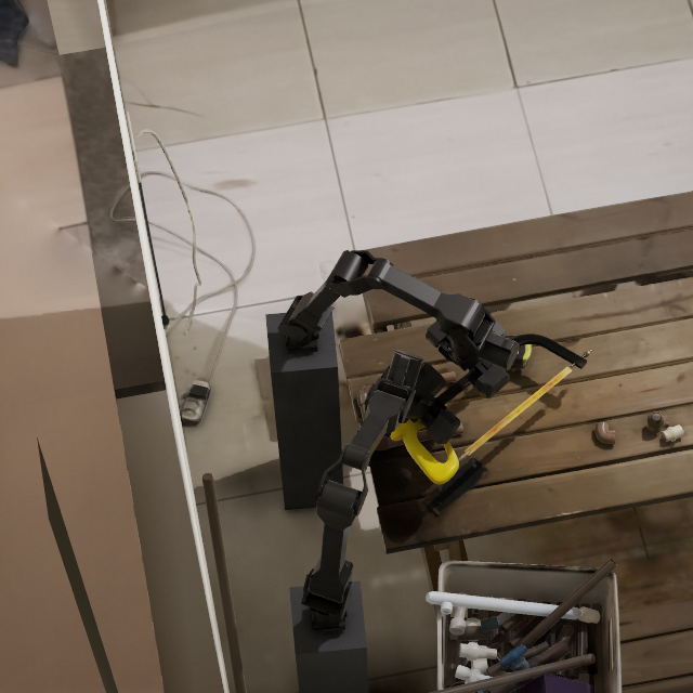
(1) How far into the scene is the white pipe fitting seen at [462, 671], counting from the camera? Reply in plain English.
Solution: Around 4.47 metres.
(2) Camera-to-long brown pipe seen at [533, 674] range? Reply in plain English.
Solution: 4.42 metres from the camera.
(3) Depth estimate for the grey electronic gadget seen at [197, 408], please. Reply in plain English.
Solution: Somewhere near 5.37 metres.
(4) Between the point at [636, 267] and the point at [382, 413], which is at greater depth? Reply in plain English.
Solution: The point at [636, 267] sits farther back.
